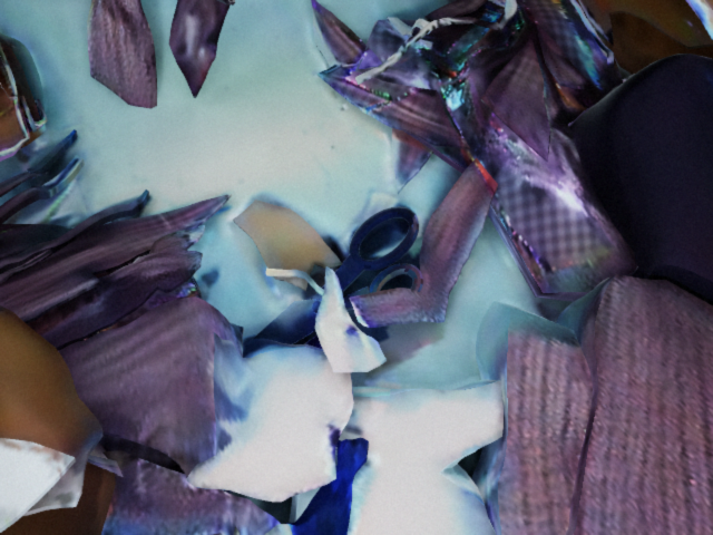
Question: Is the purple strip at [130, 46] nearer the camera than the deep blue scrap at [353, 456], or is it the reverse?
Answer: The deep blue scrap is nearer the lens.

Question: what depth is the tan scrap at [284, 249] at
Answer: I'd say 67.8 centimeters.

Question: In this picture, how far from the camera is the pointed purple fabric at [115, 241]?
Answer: It's roughly 63.7 centimeters from the lens.

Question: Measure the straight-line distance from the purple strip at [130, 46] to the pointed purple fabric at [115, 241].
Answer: 19.7 centimeters

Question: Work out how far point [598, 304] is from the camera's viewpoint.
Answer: Maybe 64.2 centimeters.

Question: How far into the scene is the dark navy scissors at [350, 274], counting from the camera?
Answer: That's 67.6 centimeters.

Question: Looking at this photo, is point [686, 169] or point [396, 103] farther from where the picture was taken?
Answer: Point [396, 103] is further.

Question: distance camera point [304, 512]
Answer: Depth: 60.8 centimeters.

